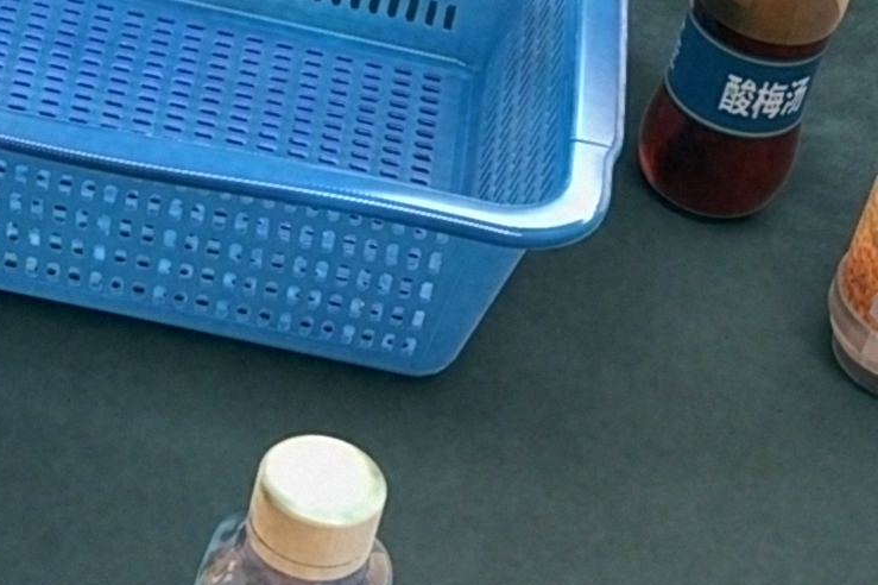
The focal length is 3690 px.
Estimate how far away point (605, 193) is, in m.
1.267
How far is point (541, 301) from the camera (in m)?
1.388
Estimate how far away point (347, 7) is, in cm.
146.7
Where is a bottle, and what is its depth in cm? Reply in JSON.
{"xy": [757, 56], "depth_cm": 138.1}
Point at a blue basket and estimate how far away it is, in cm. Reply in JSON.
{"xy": [500, 119], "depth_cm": 140.8}
